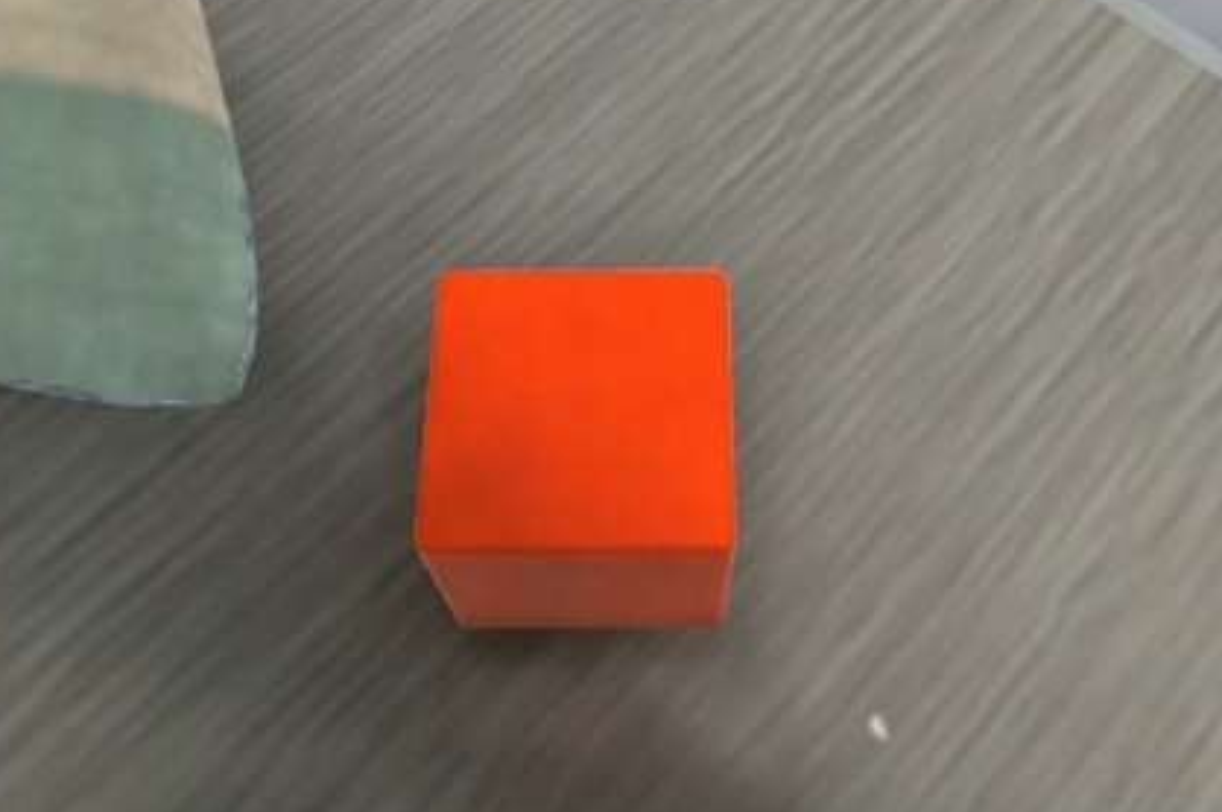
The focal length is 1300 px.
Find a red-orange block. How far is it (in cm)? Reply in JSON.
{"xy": [609, 372], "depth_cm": 10.8}
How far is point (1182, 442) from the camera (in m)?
0.132
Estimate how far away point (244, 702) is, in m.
0.120
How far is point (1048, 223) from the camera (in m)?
0.145
